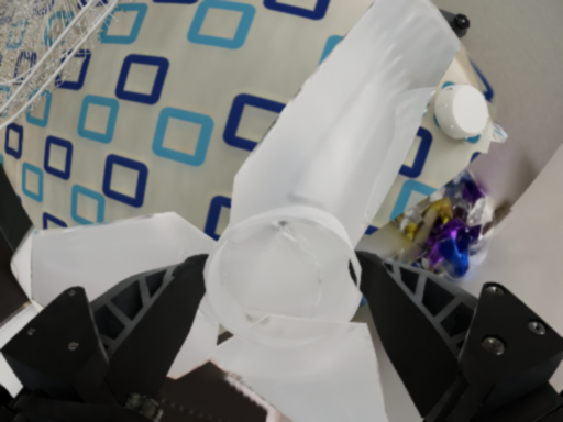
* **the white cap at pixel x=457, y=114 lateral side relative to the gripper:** Right
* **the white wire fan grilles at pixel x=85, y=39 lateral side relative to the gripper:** Left
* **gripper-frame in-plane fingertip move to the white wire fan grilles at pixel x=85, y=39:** Left 14.2 centimetres, up 14.1 centimetres
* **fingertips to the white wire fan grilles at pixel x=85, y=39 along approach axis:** 4.9 centimetres
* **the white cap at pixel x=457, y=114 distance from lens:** 16.4 centimetres
